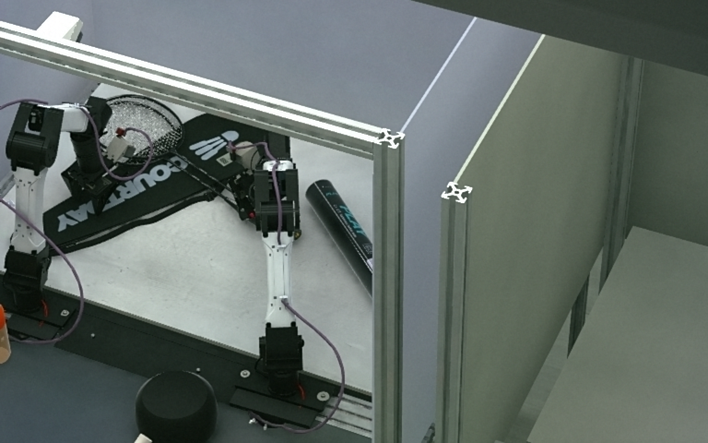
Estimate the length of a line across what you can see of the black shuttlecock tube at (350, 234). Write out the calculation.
Physical size ≈ 6.7 cm
Opposite edges: (336, 244), (362, 228)
Size in the image = √((362 − 336)² + (244 − 228)²) = 31 px
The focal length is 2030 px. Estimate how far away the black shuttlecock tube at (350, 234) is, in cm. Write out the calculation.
Depth = focal length × physical size / size in the image = 2030 × 6.7 / 31 = 438.7 cm
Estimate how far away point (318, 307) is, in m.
4.415
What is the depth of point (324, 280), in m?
4.479
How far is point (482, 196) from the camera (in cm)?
350.6
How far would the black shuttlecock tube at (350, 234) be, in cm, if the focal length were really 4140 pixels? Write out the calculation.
Depth = focal length × physical size / size in the image = 4140 × 6.7 / 31 = 894.8 cm
